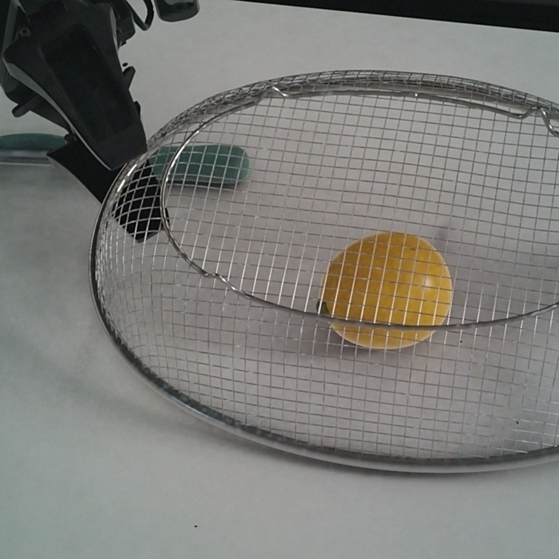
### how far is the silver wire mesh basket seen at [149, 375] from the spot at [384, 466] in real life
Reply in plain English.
The spot at [384, 466] and the silver wire mesh basket seen at [149, 375] sit about 12.2 centimetres from each other.

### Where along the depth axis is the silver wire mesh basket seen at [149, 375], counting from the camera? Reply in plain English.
The picture puts the silver wire mesh basket seen at [149, 375] at a depth of 71.3 centimetres.

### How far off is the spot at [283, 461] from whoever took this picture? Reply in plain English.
The camera sees the spot at [283, 461] at a depth of 69.3 centimetres.

